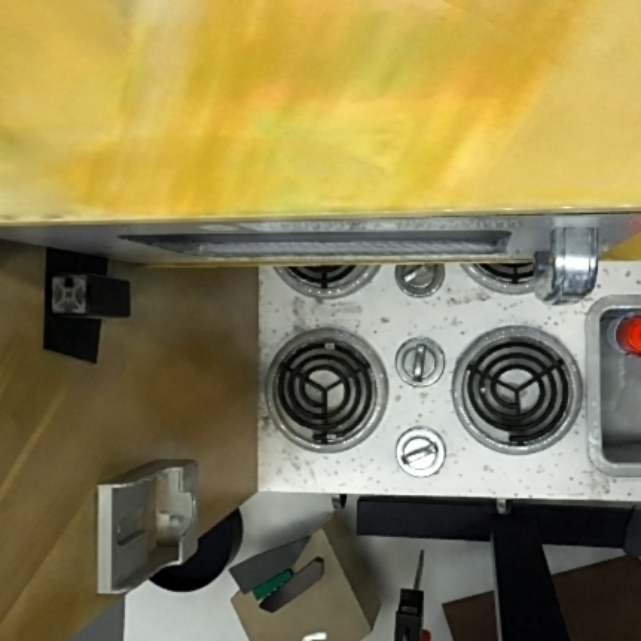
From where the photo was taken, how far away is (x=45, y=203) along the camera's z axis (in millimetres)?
267

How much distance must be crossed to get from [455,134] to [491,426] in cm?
45.0

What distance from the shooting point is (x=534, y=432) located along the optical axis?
60.5 centimetres

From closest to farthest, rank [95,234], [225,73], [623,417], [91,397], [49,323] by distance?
1. [225,73]
2. [95,234]
3. [49,323]
4. [91,397]
5. [623,417]

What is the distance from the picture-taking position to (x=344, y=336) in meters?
0.651

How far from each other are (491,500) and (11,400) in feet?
3.288

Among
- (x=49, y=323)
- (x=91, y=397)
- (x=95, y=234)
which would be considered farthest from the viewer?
(x=91, y=397)

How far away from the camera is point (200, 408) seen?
552mm

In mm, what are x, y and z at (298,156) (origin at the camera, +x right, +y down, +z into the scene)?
(-7, -64, 240)

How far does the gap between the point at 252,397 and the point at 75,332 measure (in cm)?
30.2

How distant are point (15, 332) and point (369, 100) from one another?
228 mm

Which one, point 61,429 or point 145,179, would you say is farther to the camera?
point 61,429

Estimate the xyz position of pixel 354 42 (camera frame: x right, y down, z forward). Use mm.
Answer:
(14, -108, 234)

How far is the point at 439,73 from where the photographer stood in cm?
22.6

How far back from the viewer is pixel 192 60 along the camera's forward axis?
0.251 meters

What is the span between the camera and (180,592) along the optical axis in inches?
52.04

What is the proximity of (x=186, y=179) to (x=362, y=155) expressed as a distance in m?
0.071

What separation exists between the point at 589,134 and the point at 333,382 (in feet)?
1.537

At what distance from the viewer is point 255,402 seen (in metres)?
0.679

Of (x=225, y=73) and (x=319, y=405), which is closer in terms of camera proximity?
(x=225, y=73)

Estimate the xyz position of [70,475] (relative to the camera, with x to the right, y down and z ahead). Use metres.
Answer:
(-0.144, 0.091, 0.389)

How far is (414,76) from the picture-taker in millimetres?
228

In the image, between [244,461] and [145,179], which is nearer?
[145,179]
